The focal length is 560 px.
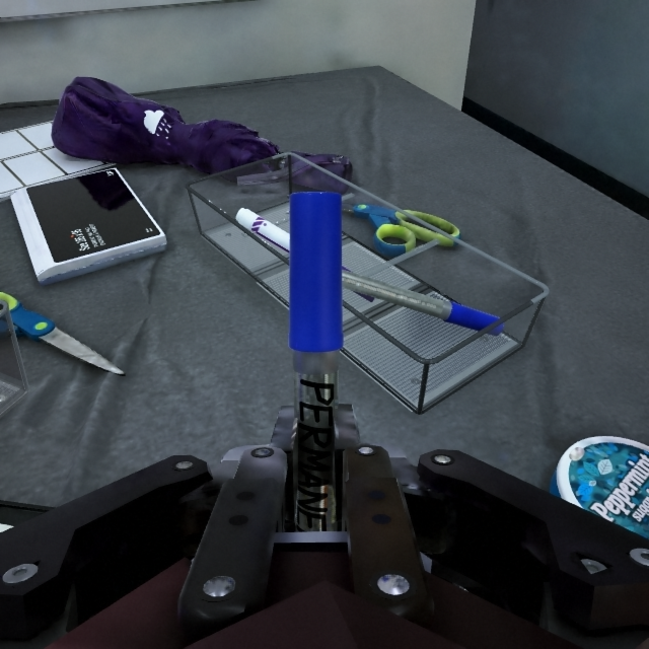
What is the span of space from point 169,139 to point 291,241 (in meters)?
0.607

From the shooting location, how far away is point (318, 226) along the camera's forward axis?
15.7 centimetres

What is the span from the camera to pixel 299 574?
97 millimetres

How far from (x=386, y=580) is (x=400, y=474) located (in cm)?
5.6

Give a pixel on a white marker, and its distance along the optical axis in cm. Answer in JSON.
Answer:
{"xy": [258, 225], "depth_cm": 47.8}

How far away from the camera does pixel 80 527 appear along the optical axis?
10.7 cm

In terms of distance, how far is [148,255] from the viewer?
54.8 cm

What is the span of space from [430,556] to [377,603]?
59 mm

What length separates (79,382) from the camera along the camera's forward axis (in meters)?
0.421

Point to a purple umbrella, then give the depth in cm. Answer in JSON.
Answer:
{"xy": [160, 137], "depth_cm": 69.8}

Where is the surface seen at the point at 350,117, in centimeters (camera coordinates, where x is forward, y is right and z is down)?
(85.5, 4.0, -31.9)

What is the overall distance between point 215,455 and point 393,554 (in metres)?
0.287

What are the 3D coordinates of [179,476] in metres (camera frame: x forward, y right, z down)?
(0.128, -0.033, 0.035)

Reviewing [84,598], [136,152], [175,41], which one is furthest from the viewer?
[175,41]

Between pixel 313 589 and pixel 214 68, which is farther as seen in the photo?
pixel 214 68

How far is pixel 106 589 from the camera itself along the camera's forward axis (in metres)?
0.117

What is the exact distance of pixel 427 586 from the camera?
0.083 m

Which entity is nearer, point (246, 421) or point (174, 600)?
point (174, 600)

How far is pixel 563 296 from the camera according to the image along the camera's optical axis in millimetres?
488
